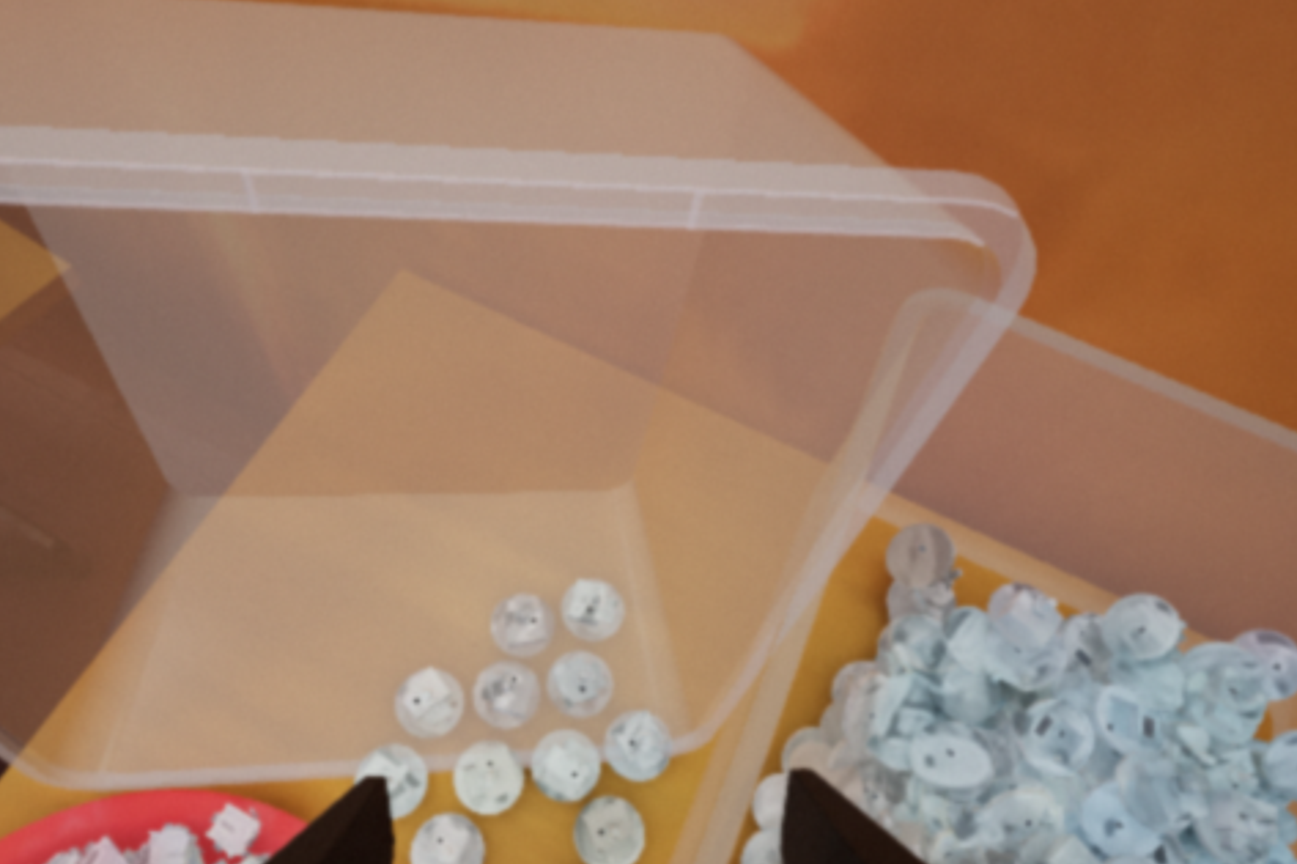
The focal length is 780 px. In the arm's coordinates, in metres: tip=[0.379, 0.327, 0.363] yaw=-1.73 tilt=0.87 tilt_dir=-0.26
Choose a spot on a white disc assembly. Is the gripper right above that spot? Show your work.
White disc assembly: pixel (434, 846)
Where the gripper would land: (516, 858)
Error right in the picture: about -0.036 m
Error up in the picture: about 0.004 m
Picture right, in the arm's axes = (cos(yaw), sin(yaw)) = (cos(-1.73), sin(-1.73)) = (-0.159, -0.987)
Picture up, in the arm's axes = (-sin(yaw), cos(yaw)) = (0.987, -0.159)
Move = error right * picture right + error up * picture up = -0.036 * (-0.159, -0.987) + 0.004 * (0.987, -0.159) = (0.010, 0.035) m
New position = tip + move = (0.379, 0.327) + (0.010, 0.035) = (0.389, 0.362) m
Length of the move = sqrt(0.010^2 + 0.035^2) = 0.036 m
Lined up (within 0.02 m)? 0.036 >= 0.02, so no
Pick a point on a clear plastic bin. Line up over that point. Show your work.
Clear plastic bin: pixel (278, 434)
Where the gripper would land: (516, 858)
Error right in the picture: about -0.122 m
Error up in the picture: about 0.182 m
Picture right, in the arm's axes = (cos(yaw), sin(yaw)) = (cos(-1.73), sin(-1.73)) = (-0.159, -0.987)
Picture up, in the arm's axes = (-sin(yaw), cos(yaw)) = (0.987, -0.159)
Move = error right * picture right + error up * picture up = -0.122 * (-0.159, -0.987) + 0.182 * (0.987, -0.159) = (0.199, 0.091) m
New position = tip + move = (0.379, 0.327) + (0.199, 0.091) = (0.578, 0.418) m
Length of the move = sqrt(0.199^2 + 0.091^2) = 0.219 m
Lined up to begin with (within 0.02 m)? 0.219 >= 0.02, so no
